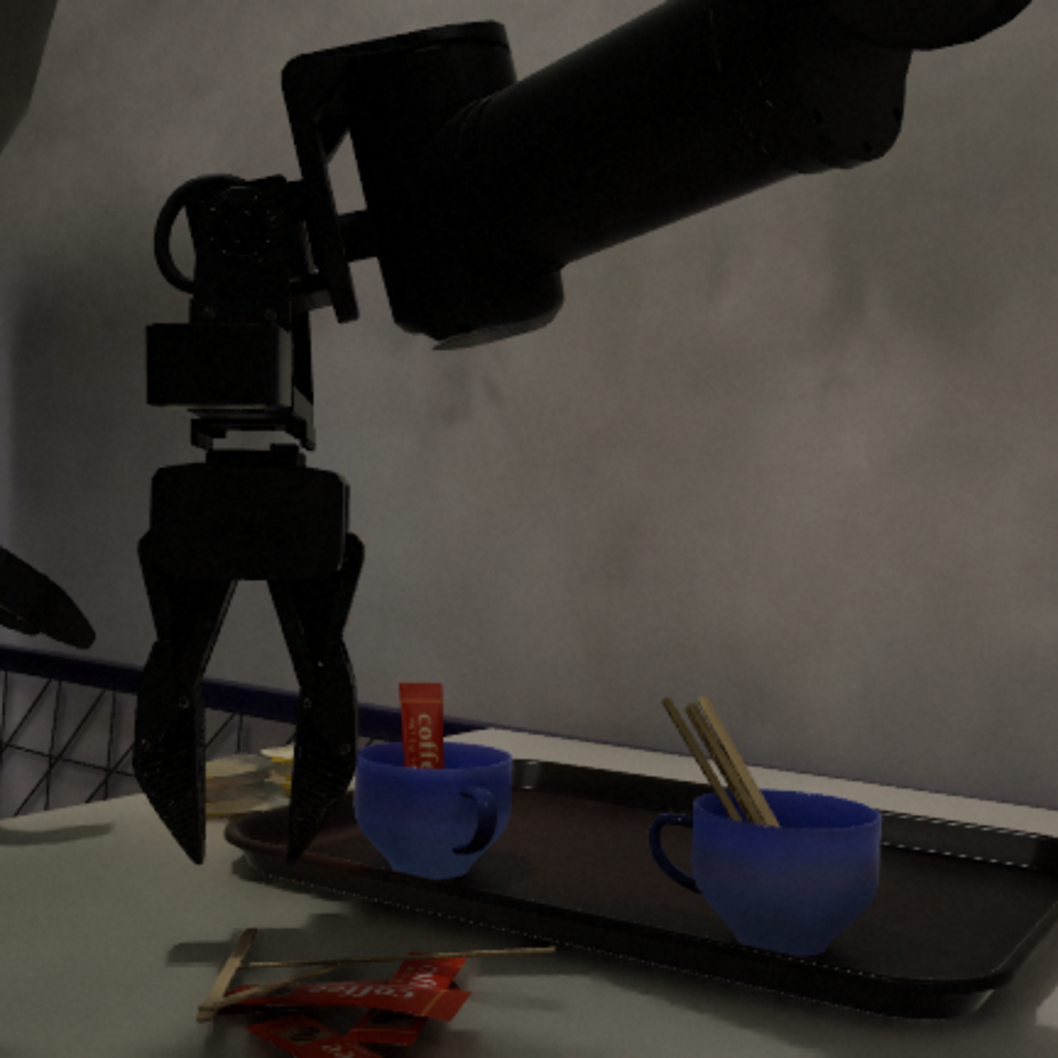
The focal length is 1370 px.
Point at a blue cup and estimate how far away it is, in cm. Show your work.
Location: (424, 829)
Opposite edges: (355, 810), (511, 810)
Size in pixels = 511 − 355 = 156 px
Physical size ≈ 8.2 cm
Depth = focal length × physical size ÷ size in pixels = 1370 × 8.2 ÷ 156 = 72.0 cm
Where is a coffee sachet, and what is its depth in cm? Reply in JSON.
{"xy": [422, 995], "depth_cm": 50.9}
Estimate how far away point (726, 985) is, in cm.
58.0
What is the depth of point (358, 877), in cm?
68.1
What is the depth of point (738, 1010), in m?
0.551
